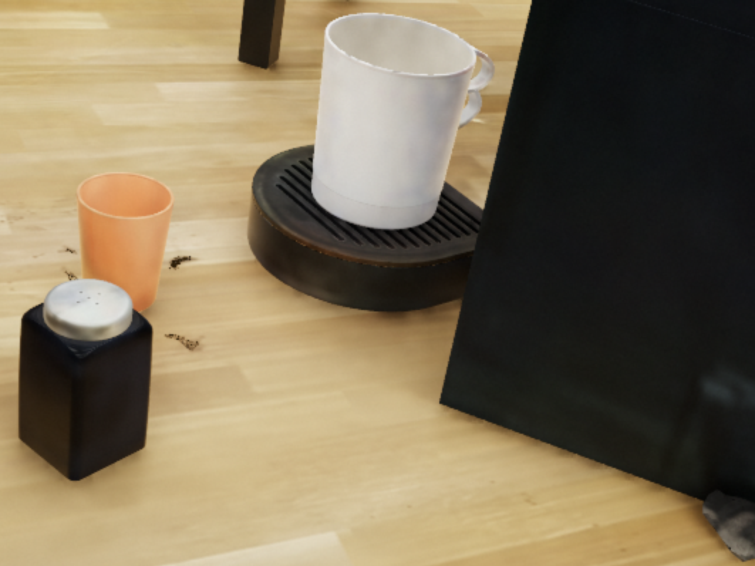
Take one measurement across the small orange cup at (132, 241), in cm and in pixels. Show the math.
Actual size ≈ 3.7 cm
Edges: (78, 231), (164, 248)
Size in pixels = √((164 − 78)² + (248 − 231)²) = 88 px
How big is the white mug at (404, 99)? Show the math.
Actual size ≈ 10.6 cm
Edges: (393, 228), (412, 18)
Size in pixels = √((412 − 393)² + (228 − 18)²) = 211 px
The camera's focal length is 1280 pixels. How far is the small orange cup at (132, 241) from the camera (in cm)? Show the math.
Distance from the camera = focal length × actual size ÷ size in pixels = 1280 × 3.7 ÷ 88 = 53.8 cm
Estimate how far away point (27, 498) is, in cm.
46.7
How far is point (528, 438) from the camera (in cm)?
55.6
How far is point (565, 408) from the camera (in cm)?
53.9
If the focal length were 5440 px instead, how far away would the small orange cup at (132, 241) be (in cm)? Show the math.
Distance from the camera = focal length × actual size ÷ size in pixels = 5440 × 3.7 ÷ 88 = 228.7 cm
